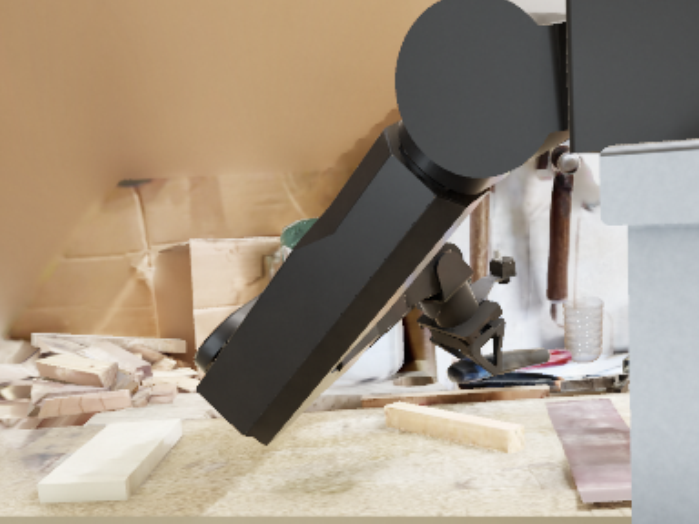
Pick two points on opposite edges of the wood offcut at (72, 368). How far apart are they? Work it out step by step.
Real size ≈ 12.4 cm
Endpoints: (36, 362), (116, 376)
Apparent size = √((116 − 36)² + (376 − 362)²) = 81 px
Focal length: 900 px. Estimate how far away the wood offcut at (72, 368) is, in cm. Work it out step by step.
Distance = focal length × real size / apparent size = 900 × 12.4 / 81 = 137.8 cm
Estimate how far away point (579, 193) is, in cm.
144.1
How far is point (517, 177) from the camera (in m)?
1.440
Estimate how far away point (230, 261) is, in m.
1.426
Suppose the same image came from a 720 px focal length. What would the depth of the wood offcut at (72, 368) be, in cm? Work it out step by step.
Distance = focal length × real size / apparent size = 720 × 12.4 / 81 = 110.2 cm
